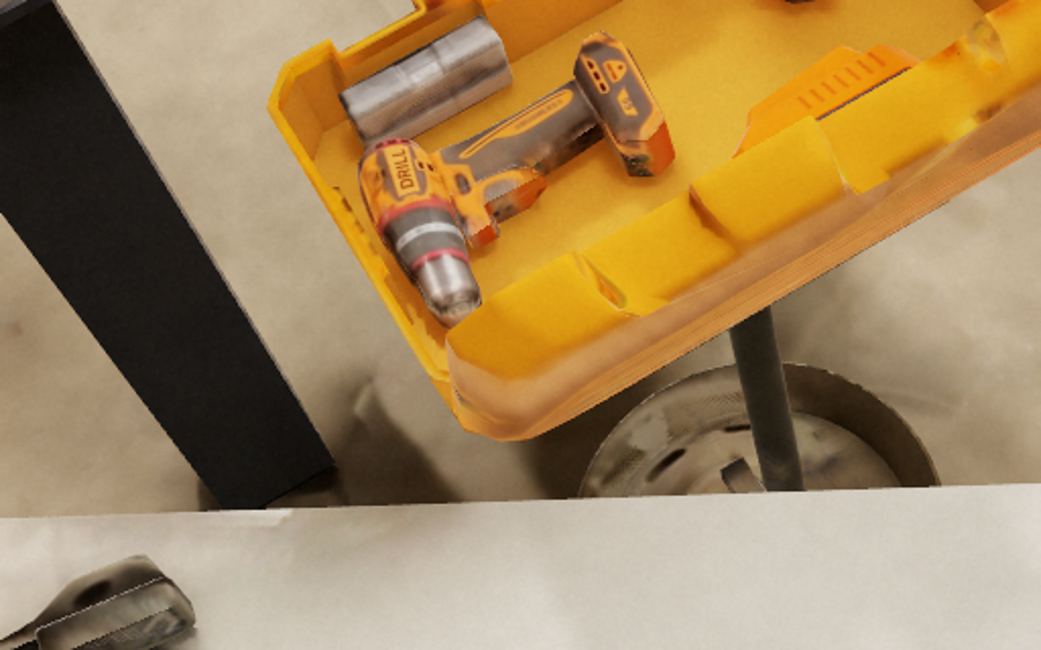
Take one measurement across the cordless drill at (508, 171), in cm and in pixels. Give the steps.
Actual size ≈ 21.5 cm
Endpoints: (388, 252), (645, 81)
Size in the image = √((645 − 388)² + (252 − 81)²) = 309 px
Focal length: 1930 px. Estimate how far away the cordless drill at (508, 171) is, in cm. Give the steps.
Distance from the camera = focal length × actual size ÷ size in the image = 1930 × 21.5 ÷ 309 = 134.3 cm
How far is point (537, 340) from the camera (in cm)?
89.4
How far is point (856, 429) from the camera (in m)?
2.027
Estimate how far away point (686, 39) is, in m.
1.441
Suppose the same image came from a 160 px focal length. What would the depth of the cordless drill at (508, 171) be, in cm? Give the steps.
Distance from the camera = focal length × actual size ÷ size in the image = 160 × 21.5 ÷ 309 = 11.1 cm
